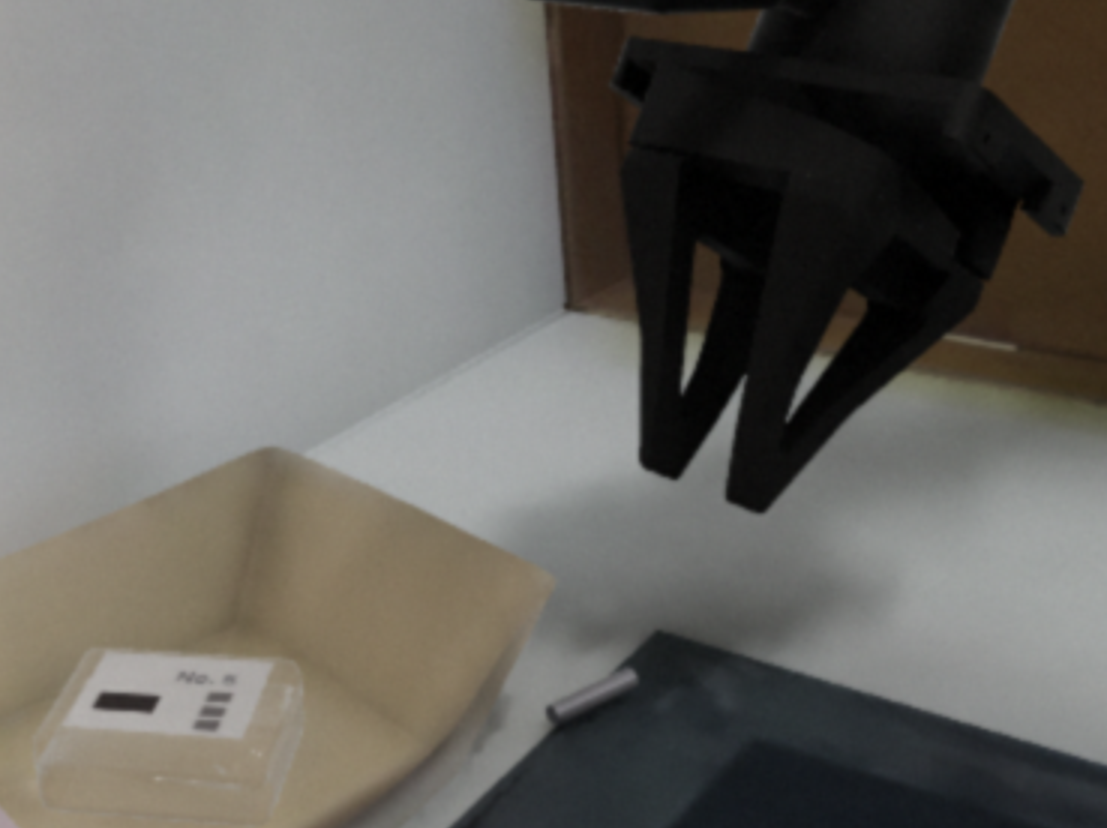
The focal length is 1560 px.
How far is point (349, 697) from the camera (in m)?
0.406
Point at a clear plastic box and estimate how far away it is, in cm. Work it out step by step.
Position in the image: (217, 712)
Edges: (39, 728), (296, 744)
Size in pixels = √((296 - 39)² + (744 - 728)²) = 257 px
True size ≈ 6.0 cm
Distance from the camera = focal length × true size / size in pixels = 1560 × 6.0 / 257 = 36.4 cm
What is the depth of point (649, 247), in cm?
38.2
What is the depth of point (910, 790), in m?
0.359
